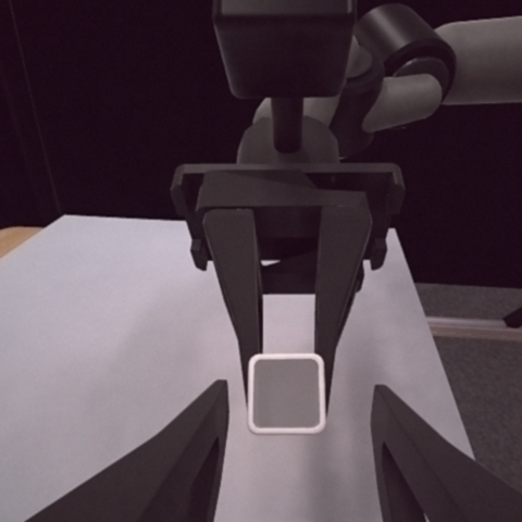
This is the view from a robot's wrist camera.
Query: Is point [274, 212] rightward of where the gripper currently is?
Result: No
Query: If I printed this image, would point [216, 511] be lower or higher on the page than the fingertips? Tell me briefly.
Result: In the image, point [216, 511] appears lower than the fingertips.
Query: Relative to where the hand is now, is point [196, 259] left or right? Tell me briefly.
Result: Left.
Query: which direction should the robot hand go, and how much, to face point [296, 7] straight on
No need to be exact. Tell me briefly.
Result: Approximately 0cm left and 10cm up.
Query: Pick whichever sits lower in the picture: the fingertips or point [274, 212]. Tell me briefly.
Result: In the picture, the fingertips appear lower than point [274, 212].
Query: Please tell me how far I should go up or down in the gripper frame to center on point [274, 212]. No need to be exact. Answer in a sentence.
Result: Move the gripper 3cm up.
